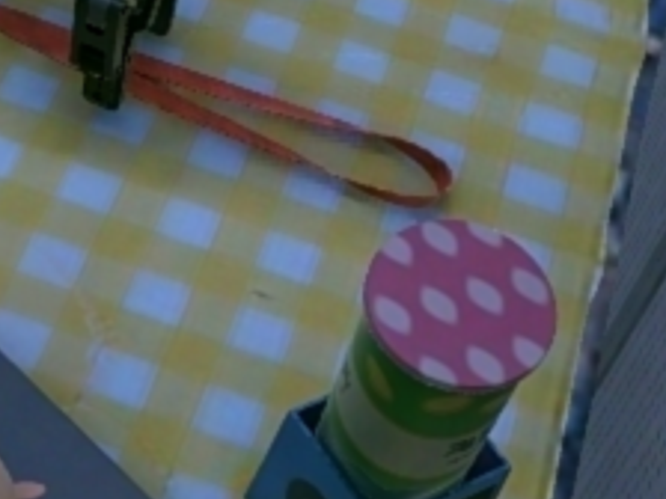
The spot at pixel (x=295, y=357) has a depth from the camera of 86.4 cm.
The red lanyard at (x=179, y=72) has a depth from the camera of 97.1 cm.
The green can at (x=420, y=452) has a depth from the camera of 67.1 cm.
